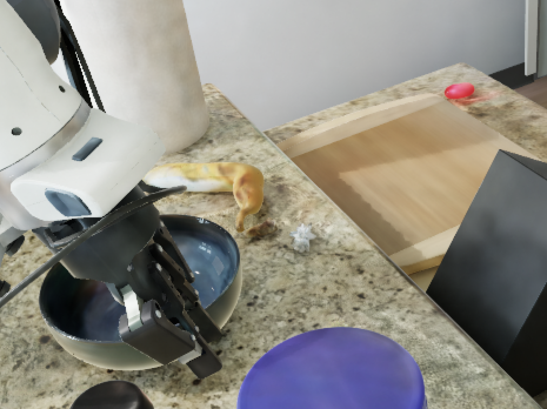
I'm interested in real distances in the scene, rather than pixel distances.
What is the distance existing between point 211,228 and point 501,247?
29.2 centimetres

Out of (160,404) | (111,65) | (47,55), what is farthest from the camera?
(111,65)

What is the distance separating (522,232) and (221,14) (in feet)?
6.170

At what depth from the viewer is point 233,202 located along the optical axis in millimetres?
997

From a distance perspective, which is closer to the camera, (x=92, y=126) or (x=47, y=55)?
(x=92, y=126)

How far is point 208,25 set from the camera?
2.512 metres

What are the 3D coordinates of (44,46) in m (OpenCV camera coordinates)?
(-0.167, -0.116, 0.633)

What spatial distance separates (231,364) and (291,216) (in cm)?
23.3

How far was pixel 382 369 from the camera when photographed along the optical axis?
1.638ft

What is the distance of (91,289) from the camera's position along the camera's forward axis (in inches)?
33.83

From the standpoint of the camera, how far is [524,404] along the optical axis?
0.673 m

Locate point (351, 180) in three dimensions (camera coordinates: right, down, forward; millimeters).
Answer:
(109, -34, 1145)

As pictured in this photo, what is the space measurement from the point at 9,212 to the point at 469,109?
0.926 meters

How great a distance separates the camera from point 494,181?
2.668 ft

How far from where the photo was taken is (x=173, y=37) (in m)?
1.051

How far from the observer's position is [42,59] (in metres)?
0.539

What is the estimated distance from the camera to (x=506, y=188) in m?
0.798

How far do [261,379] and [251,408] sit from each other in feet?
0.076

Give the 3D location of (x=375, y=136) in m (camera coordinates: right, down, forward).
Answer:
(0.154, -0.102, 1.233)

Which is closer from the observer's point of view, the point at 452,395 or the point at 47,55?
the point at 47,55

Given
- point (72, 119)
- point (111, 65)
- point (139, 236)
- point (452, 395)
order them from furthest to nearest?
point (111, 65)
point (452, 395)
point (139, 236)
point (72, 119)

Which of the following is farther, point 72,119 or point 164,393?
point 164,393

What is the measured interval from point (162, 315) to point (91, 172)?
0.124m
